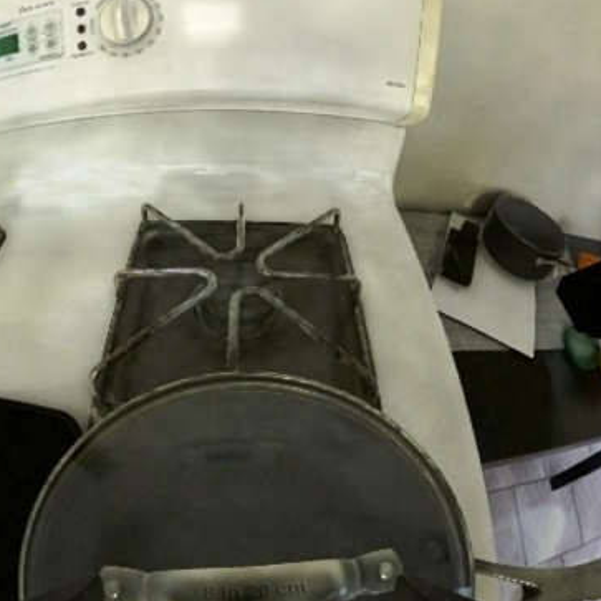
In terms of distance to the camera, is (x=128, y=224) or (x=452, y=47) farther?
(x=452, y=47)

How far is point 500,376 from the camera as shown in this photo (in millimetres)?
528

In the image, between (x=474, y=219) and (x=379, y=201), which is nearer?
(x=379, y=201)

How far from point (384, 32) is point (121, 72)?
24.9 centimetres

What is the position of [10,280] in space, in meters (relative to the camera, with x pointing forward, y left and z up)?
(0.323, 0.293, 0.025)

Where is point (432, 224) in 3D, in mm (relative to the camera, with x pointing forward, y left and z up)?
(742, -264, 151)

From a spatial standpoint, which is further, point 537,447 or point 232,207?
point 537,447

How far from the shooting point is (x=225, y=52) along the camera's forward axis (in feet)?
1.000

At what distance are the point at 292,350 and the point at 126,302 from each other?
154 millimetres

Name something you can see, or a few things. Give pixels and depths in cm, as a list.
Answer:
- white board [502,302]: 62.1 cm
- stove grate [338,278]: 32.6 cm
- oven knob [120,12]: 24.8 cm

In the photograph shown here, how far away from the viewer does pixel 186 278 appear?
37.7 centimetres

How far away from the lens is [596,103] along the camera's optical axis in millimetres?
572

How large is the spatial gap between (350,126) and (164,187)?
0.741 feet

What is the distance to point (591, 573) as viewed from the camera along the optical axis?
0.405ft

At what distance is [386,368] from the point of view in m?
0.316

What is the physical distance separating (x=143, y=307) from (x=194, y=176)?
0.587 feet

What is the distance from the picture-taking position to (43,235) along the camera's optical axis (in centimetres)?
37.0

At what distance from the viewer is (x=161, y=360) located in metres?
0.314
